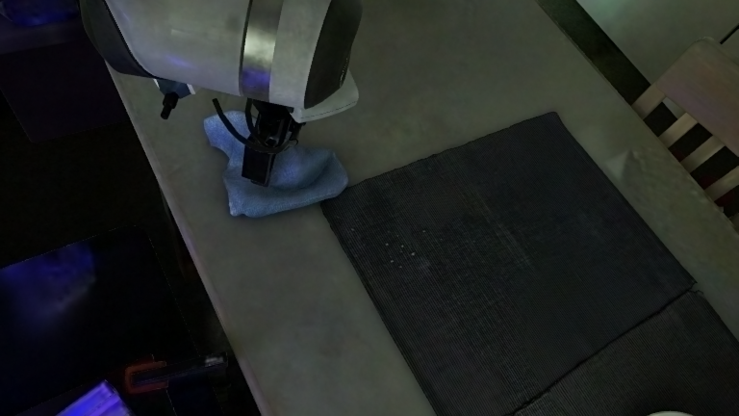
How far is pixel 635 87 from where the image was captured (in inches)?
83.33

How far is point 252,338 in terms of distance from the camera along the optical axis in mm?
574

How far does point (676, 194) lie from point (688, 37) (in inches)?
57.09

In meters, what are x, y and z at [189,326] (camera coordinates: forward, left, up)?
(1.292, 0.447, -0.294)

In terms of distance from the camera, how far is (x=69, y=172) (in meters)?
1.418

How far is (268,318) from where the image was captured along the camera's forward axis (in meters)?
0.589

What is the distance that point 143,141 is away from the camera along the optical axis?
2.177 ft

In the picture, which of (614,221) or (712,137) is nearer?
(614,221)

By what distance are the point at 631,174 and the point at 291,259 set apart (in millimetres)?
554

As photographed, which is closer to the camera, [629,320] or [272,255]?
[272,255]

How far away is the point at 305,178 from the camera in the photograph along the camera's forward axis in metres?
0.661

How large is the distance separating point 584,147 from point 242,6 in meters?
0.651

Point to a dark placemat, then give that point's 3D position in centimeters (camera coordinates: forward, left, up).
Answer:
(562,265), at (70.7, -26.1, -7.8)

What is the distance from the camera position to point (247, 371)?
0.558 m

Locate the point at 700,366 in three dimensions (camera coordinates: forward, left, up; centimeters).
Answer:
(67.8, -43.1, -20.6)

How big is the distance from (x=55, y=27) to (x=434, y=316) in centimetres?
101.1

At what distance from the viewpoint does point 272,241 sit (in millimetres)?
635

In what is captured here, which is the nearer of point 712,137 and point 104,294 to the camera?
point 104,294
